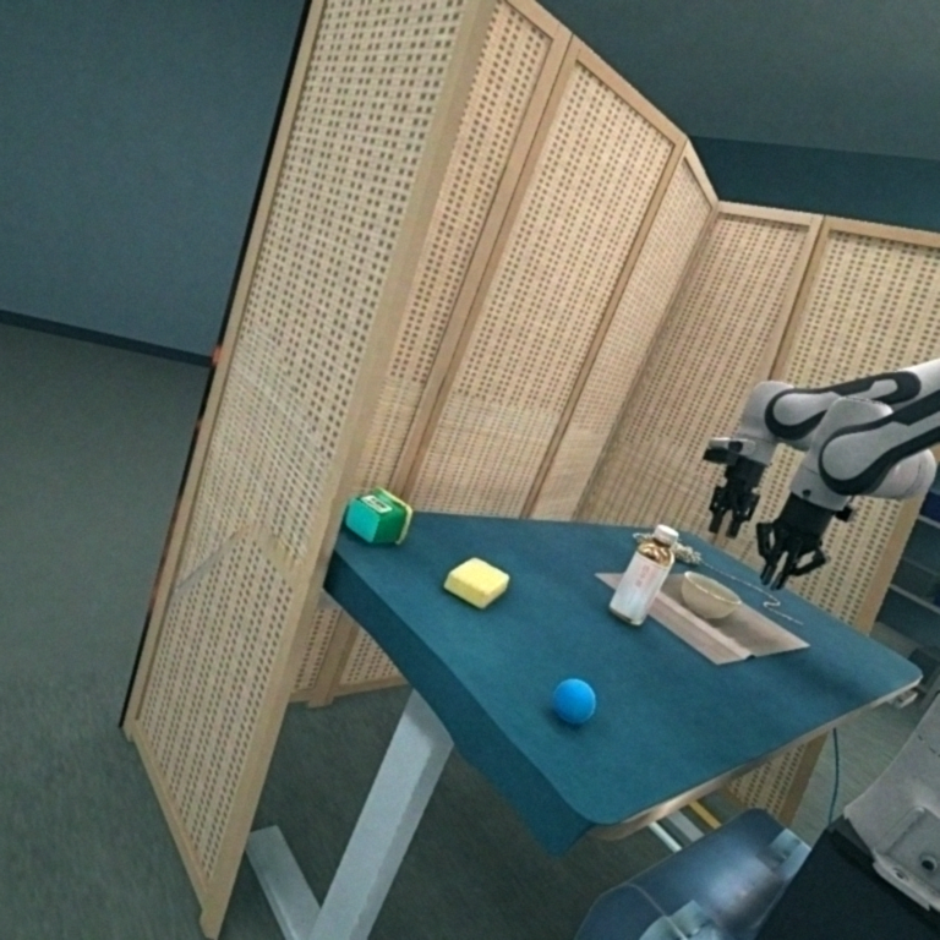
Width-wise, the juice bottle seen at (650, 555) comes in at 6.3 centimetres.
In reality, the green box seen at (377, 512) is 9.9 centimetres wide.
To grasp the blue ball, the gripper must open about 4.9 centimetres.
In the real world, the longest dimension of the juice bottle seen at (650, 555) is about 15.3 centimetres.
